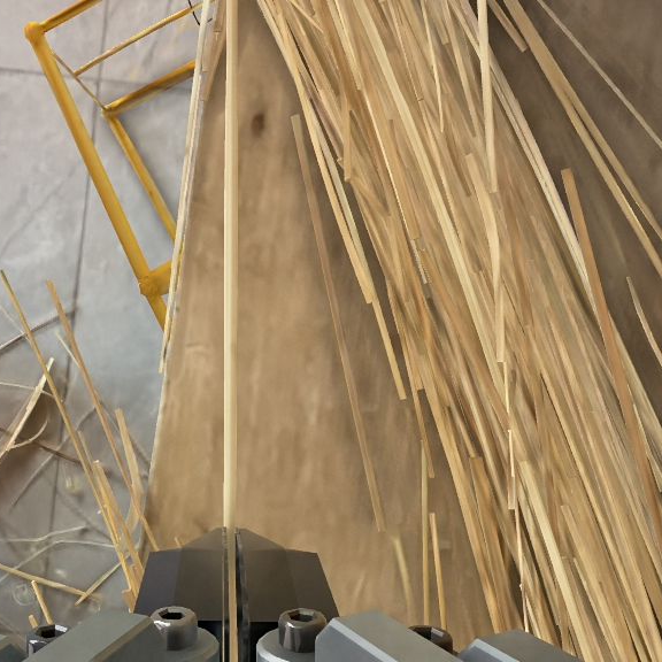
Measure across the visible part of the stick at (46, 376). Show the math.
True size: about 11.1 cm
Edges: (1, 270), (117, 543)
Size in pixels = sqrt((117 - 1)^2 + (543 - 270)^2) = 297 px
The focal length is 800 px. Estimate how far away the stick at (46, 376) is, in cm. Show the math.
Distance = focal length * true size / size in pixels = 800 * 11.1 / 297 = 29.9 cm
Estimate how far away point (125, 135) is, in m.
0.70
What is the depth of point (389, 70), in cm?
27.7
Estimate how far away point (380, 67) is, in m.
0.28
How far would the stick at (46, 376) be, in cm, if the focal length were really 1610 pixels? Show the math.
Distance = focal length * true size / size in pixels = 1610 * 11.1 / 297 = 60.2 cm
